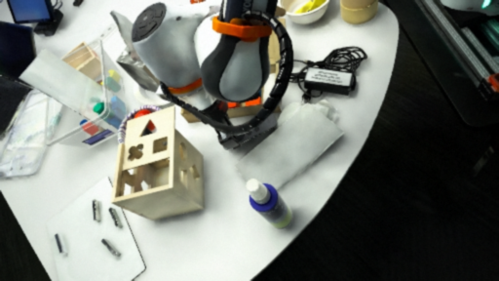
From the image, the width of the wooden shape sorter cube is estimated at 19.6 centimetres.
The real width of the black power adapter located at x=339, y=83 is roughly 5.3 centimetres.
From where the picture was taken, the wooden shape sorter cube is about 59.7 centimetres away.
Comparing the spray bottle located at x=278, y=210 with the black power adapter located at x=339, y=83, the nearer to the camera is the spray bottle.
